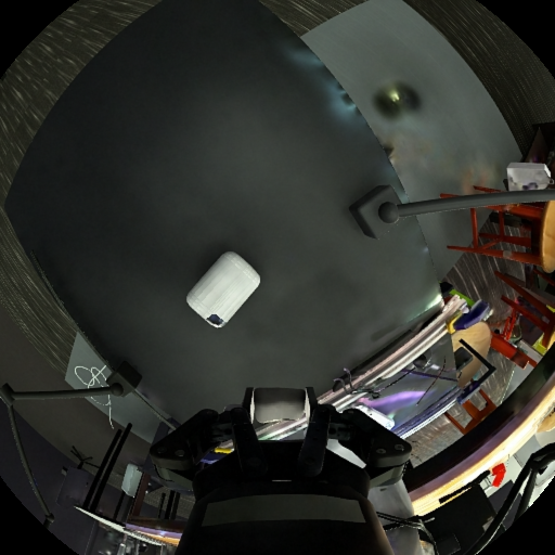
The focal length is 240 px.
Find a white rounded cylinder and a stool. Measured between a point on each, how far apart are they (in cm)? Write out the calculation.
White rounded cylinder: at (211, 304), depth: about 24.3 cm
Stool: at (506, 280), depth: about 108.4 cm
Offset in the image plane: about 166.8 cm
Depth offset = 108.4 - 24.3 = 84.1 cm
Distance = sqrt(offset in the image plane^2 + depth offset^2) = sqrt(166.8^2 + 84.1^2) = 186.8 cm
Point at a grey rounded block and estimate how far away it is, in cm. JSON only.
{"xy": [274, 400], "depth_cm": 17.0}
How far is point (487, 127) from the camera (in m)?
0.882
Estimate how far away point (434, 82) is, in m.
0.817
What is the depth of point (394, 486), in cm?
26.6
